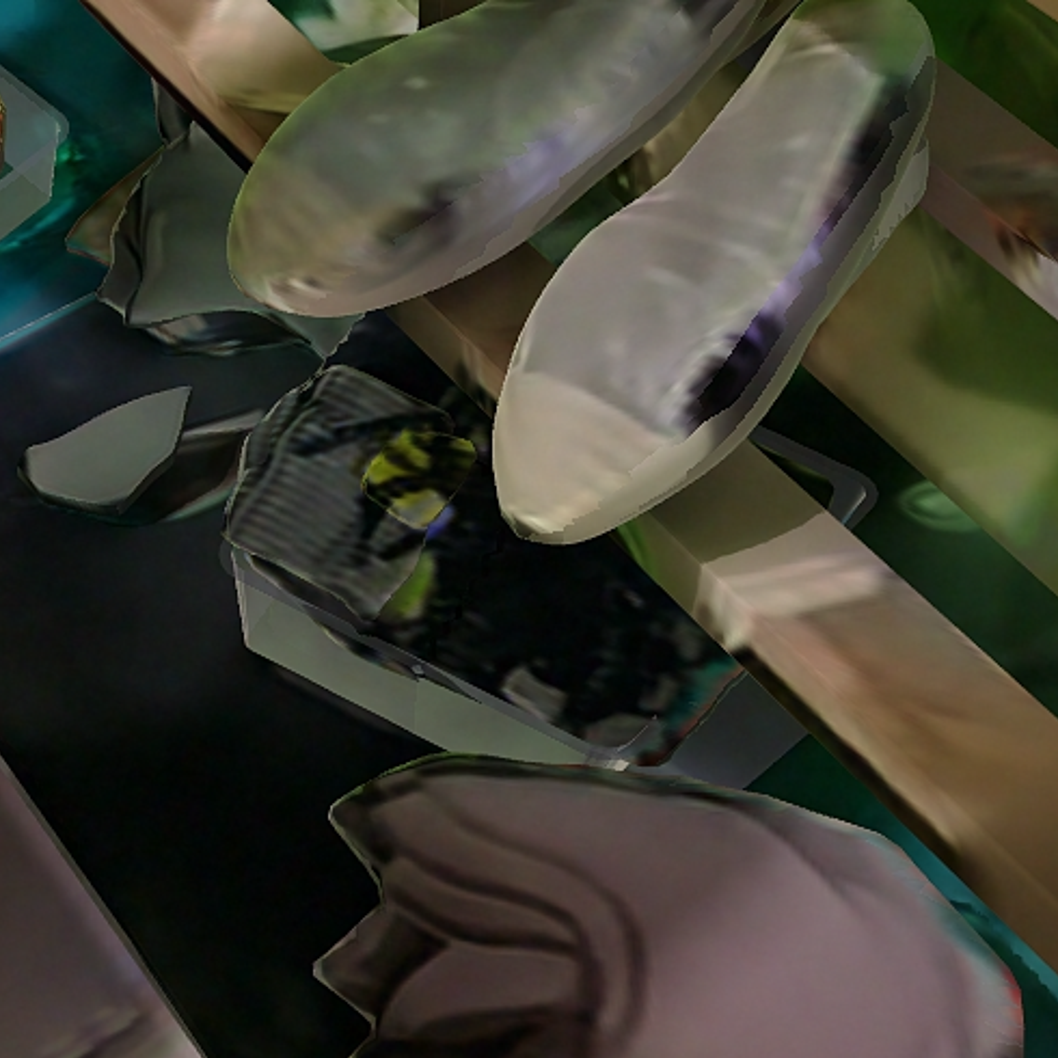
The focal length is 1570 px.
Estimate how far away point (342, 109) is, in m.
0.427
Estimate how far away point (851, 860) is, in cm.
55.9
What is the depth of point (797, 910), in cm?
55.1
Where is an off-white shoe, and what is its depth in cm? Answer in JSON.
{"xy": [689, 309], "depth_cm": 38.5}
